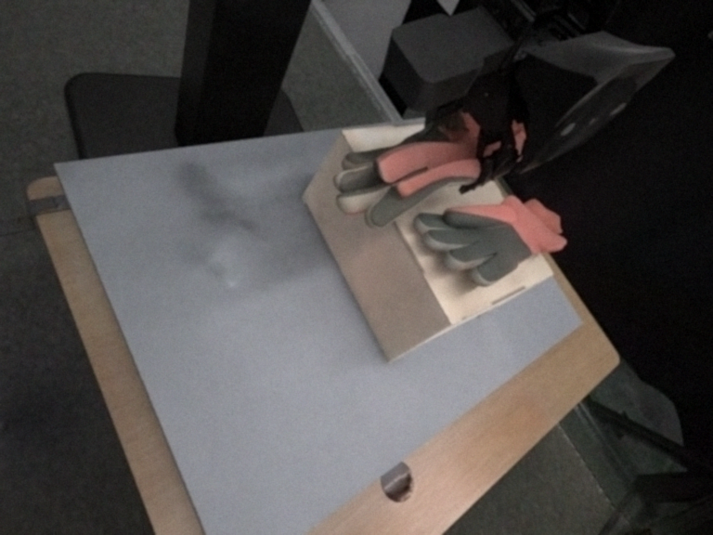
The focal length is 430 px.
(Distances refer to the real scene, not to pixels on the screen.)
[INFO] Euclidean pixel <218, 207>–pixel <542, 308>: 56.9 centimetres
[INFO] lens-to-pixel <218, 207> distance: 58.2 centimetres
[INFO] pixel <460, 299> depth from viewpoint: 48.6 centimetres
